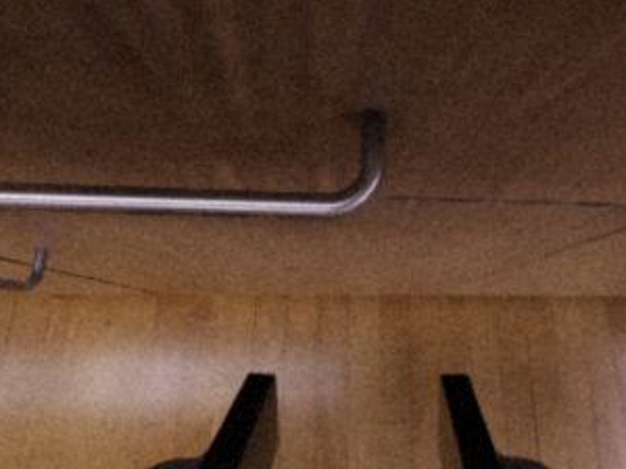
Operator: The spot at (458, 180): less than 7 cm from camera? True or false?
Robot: False.
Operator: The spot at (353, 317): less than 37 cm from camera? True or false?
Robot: False.
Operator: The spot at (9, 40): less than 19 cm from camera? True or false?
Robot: True.
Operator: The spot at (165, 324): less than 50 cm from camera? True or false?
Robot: False.
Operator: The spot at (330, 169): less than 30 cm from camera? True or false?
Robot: True.
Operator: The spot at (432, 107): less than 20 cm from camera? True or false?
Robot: True.
